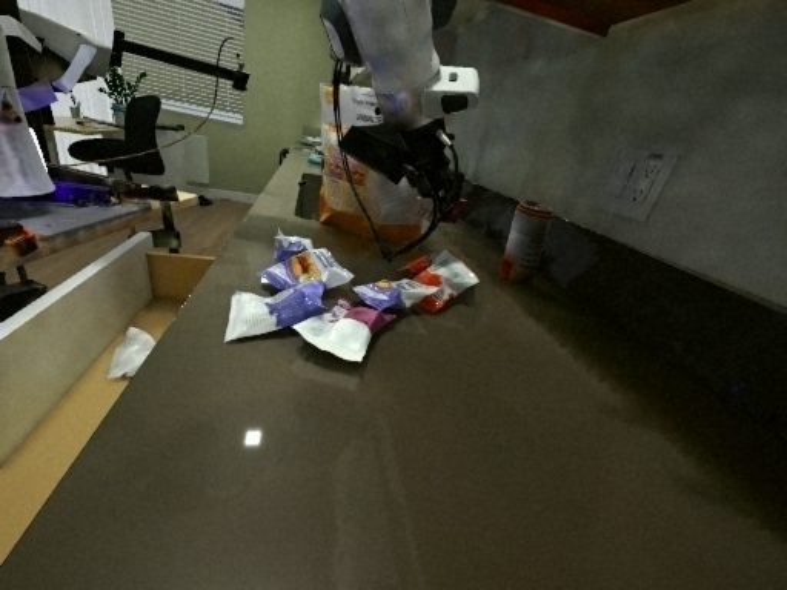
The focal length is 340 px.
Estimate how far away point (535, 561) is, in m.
0.193
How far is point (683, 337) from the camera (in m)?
0.447
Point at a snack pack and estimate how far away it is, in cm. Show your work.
Position in the image: (288, 311)
Edge pixels: (229, 316), (321, 295)
Size in the image = √((321 − 229)² + (316 − 295)²) = 94 px
Actual size ≈ 9.5 cm
Distance = focal length × actual size ÷ size in the image = 340 × 9.5 ÷ 94 = 34.4 cm
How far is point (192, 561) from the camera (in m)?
0.165
